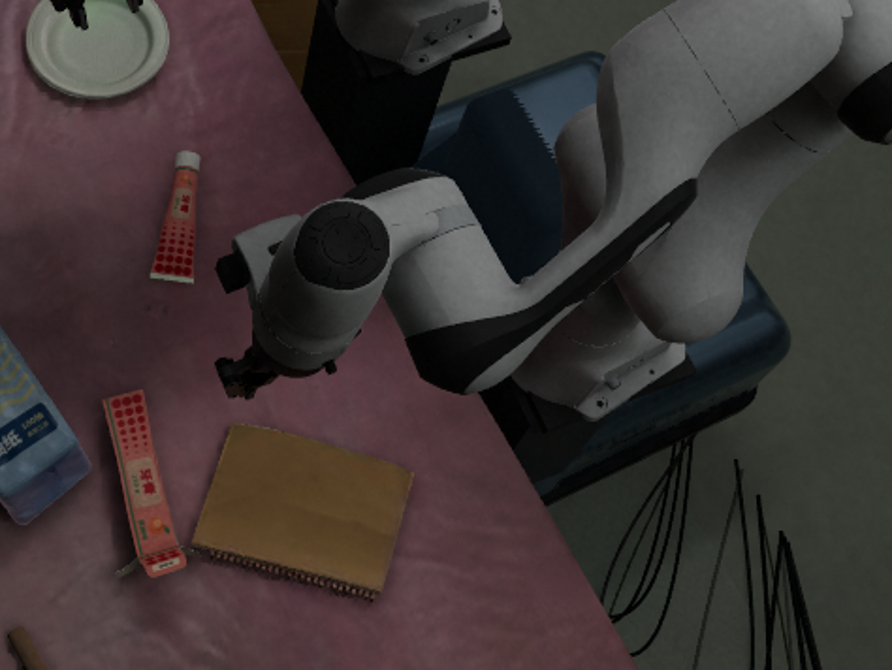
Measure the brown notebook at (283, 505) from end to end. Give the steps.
Actual size ≈ 20.8 cm
Edge pixels: (211, 486), (396, 536)
Apparent size = √((396 − 211)² + (536 − 486)²) = 192 px
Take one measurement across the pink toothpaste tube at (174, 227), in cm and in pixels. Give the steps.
Actual size ≈ 13.9 cm
Edge pixels: (172, 280), (177, 167)
Apparent size = √((177 − 172)² + (280 − 167)²) = 113 px
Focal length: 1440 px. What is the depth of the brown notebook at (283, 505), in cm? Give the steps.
Depth = focal length × actual size / apparent size = 1440 × 20.8 / 192 = 156.0 cm
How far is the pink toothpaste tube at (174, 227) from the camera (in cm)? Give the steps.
Depth = focal length × actual size / apparent size = 1440 × 13.9 / 113 = 177.1 cm
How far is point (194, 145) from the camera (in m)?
1.786
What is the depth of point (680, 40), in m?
1.071
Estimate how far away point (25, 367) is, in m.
1.514
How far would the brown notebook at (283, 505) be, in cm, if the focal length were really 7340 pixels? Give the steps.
Depth = focal length × actual size / apparent size = 7340 × 20.8 / 192 = 795.2 cm
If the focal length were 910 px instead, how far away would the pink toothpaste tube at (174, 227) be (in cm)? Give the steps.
Depth = focal length × actual size / apparent size = 910 × 13.9 / 113 = 111.9 cm
